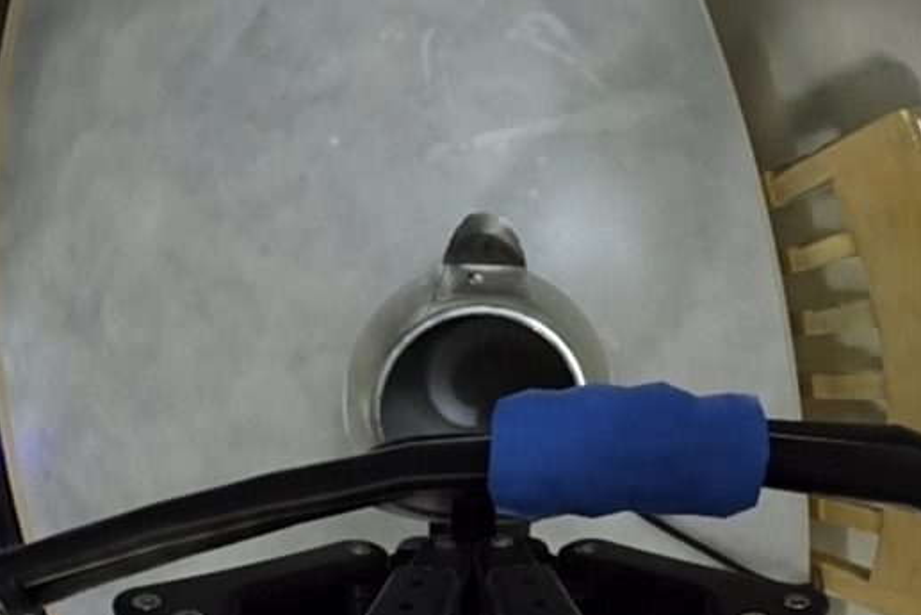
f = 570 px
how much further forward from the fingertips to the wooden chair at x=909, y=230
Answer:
16.5 cm
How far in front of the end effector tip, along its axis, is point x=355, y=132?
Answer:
26.8 cm
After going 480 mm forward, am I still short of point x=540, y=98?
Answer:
no
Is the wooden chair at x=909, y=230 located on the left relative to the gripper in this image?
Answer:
no
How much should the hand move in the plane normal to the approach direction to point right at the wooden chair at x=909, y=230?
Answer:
right: 33.0 cm, up: 13.0 cm
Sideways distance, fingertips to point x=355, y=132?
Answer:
left: 9.4 cm
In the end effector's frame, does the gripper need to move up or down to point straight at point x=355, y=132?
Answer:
up
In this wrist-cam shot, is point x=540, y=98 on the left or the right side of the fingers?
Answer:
right
